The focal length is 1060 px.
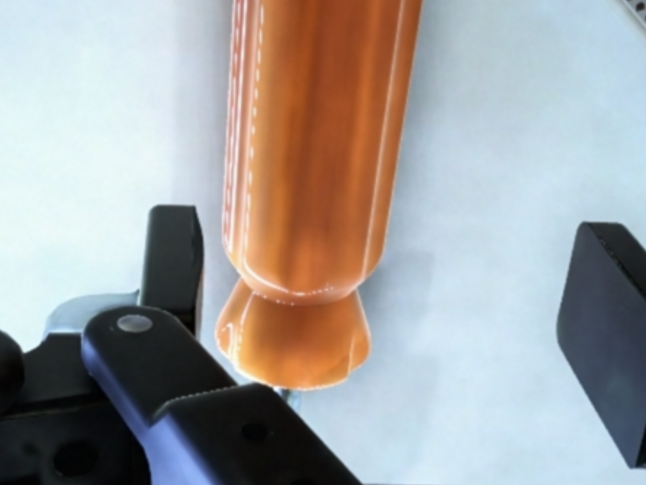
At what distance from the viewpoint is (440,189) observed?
0.209 m

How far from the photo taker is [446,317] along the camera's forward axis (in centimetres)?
22.2

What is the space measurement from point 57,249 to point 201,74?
50mm

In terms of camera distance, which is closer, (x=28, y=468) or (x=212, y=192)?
(x=28, y=468)

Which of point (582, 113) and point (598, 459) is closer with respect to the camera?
point (582, 113)

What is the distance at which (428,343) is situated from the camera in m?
0.225

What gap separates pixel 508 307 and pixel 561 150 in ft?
0.115

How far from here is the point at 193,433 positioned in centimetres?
9.4

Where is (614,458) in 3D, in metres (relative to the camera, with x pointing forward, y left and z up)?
(0.237, -0.064, -0.048)

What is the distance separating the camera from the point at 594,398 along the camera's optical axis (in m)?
0.158

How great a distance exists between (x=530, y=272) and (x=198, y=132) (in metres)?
0.072

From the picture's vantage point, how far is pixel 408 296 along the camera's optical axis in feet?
0.723

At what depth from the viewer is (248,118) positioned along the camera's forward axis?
0.579 feet

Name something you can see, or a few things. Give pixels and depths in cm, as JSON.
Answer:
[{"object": "orange screwdriver", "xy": [291, 61], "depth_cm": 16.6}]

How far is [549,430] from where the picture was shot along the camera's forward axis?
0.770ft

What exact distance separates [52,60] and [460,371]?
0.347ft

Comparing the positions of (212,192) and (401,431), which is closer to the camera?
(212,192)

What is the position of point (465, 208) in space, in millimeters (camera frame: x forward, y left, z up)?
(210, -28, 7)
